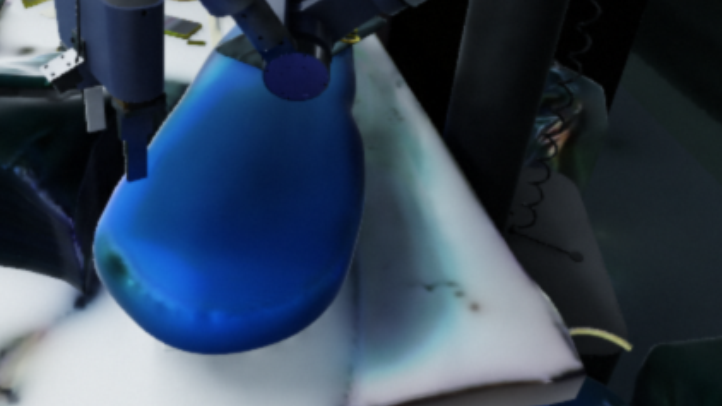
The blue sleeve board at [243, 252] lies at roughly 714 millimetres from the camera.
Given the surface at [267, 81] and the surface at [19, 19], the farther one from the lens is the surface at [19, 19].
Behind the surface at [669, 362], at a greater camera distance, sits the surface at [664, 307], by 820 millimetres.
